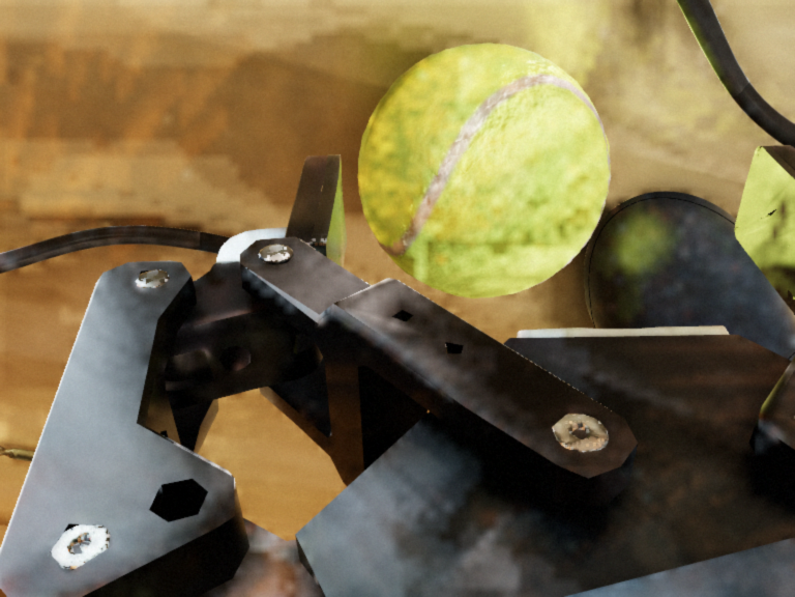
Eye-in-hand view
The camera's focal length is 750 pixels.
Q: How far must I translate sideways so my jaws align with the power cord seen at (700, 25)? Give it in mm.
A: Just about 45 millimetres to the right.
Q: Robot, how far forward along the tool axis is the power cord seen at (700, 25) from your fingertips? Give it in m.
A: Approximately 0.031 metres.
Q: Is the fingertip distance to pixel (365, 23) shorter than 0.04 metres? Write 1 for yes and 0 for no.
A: 0
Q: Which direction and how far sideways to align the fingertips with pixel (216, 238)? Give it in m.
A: 0.086 metres to the left, approximately.
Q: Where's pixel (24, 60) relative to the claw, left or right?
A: Left!
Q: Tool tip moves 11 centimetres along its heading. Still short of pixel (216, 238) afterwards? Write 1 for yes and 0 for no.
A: 0
